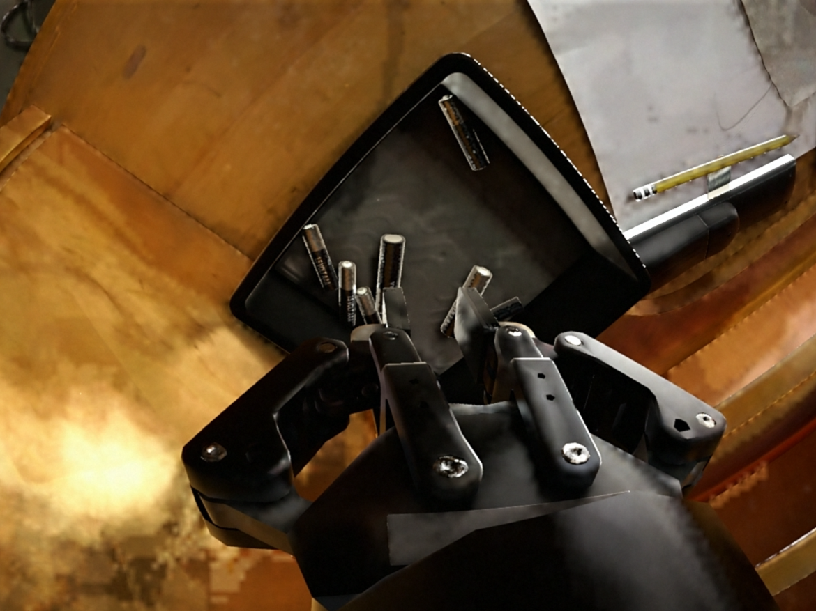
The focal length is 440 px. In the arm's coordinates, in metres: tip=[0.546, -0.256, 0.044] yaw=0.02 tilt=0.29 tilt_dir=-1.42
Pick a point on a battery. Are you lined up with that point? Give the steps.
Battery: pixel (394, 250)
Going straight down, the gripper lands at: (399, 204)
Error right in the image ≈ -0.003 m
Error up in the image ≈ -0.021 m
Image right, in the arm's axes = (cos(yaw), sin(yaw)) = (cos(0.02), sin(0.02)) = (1.000, 0.020)
Image up, in the arm's axes = (-sin(yaw), cos(yaw)) = (-0.020, 1.000)
Move = error right × image right + error up × image up = -0.003 × (1.000, 0.020) + (-0.021) × (-0.020, 1.000) = (-0.003, -0.021) m
New position = tip + move = (0.546, -0.256) + (-0.003, -0.021) = (0.543, -0.277) m
Distance to move = √((-0.003)² + (-0.021)²) = 0.021 m
Lined up (within 0.02 m)? 0.021 ≥ 0.02, so no
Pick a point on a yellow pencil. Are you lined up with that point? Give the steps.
Yellow pencil: pixel (688, 176)
Going straight down, the gripper lands at: (399, 204)
Error right in the image ≈ 0.200 m
Error up in the image ≈ 0.032 m
Image right, in the arm's axes = (cos(yaw), sin(yaw)) = (cos(0.02), sin(0.02)) = (1.000, 0.020)
Image up, in the arm's axes = (-sin(yaw), cos(yaw)) = (-0.020, 1.000)
Move = error right × image right + error up × image up = 0.200 × (1.000, 0.020) + 0.032 × (-0.020, 1.000) = (0.199, 0.036) m
New position = tip + move = (0.546, -0.256) + (0.199, 0.036) = (0.745, -0.220) m
Distance to move = √(0.199² + 0.036²) = 0.202 m
Lined up (within 0.02 m)? 0.202 ≥ 0.02, so no
